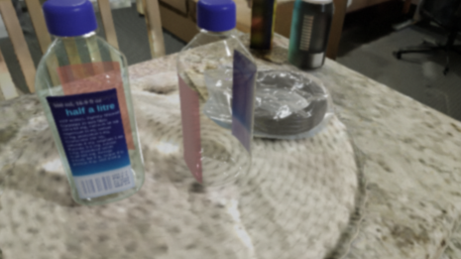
(1) Not the length, the width: how wide is the clear water bottle near 214,139?
A. 37 mm B. 118 mm C. 66 mm D. 211 mm
Solution: C
(2) In terms of depth, which comes first from the camera: the clear water bottle near 214,139 or the black can?
A. the clear water bottle B. the black can
Solution: A
(3) Estimate the real-world distance between the clear water bottle near 214,139 and the black can near 314,41.
A. 139 mm B. 288 mm
Solution: B
